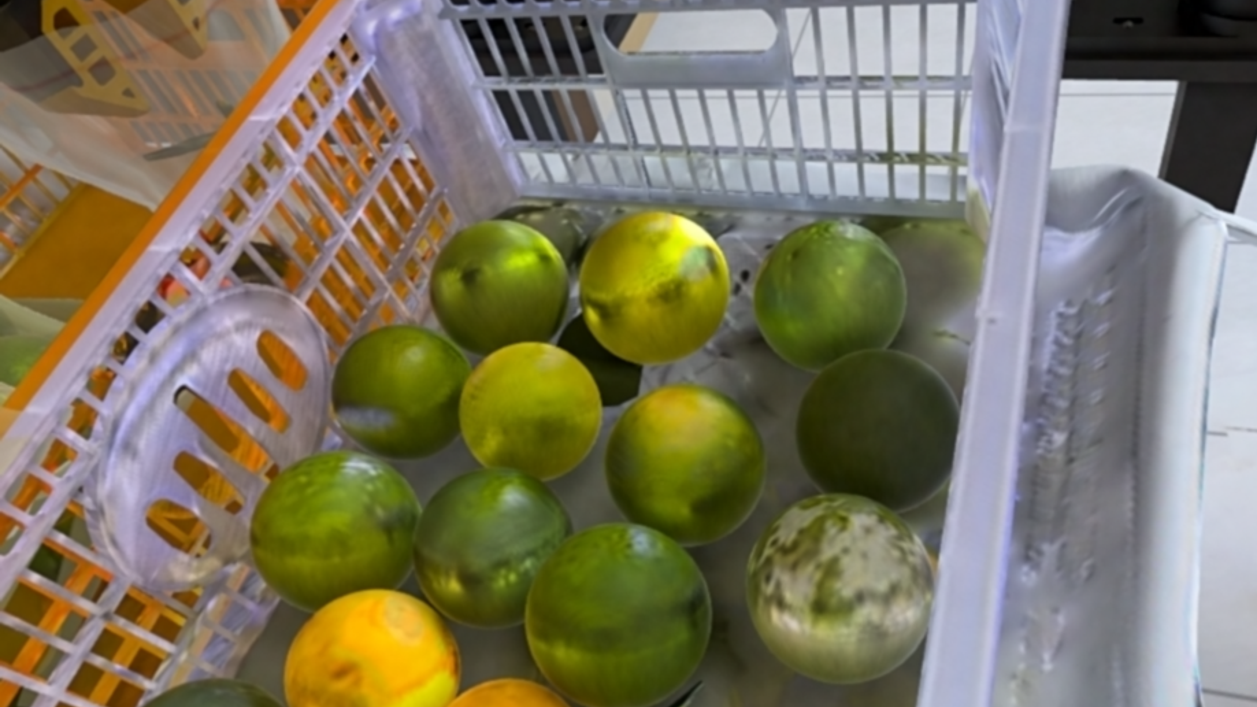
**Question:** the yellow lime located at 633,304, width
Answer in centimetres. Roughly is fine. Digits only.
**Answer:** 6

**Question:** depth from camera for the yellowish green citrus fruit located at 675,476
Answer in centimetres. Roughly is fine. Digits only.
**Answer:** 32

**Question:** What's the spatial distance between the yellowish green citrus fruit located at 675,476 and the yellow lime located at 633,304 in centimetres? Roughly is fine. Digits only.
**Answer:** 8

